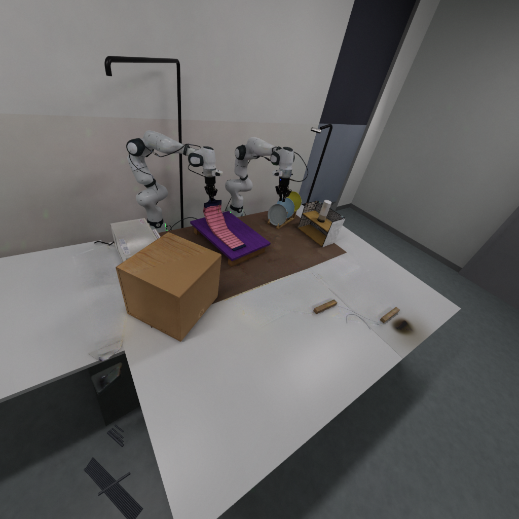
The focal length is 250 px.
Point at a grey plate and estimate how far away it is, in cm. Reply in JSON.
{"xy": [277, 213], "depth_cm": 219.1}
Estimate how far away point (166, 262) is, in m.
1.174
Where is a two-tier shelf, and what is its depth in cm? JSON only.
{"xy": [322, 231], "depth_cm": 227.5}
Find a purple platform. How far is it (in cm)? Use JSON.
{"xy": [238, 229], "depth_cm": 191.5}
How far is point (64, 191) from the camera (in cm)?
189.7
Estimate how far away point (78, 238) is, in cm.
215.8
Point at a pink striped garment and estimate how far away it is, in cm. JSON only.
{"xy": [228, 239], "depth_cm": 178.2}
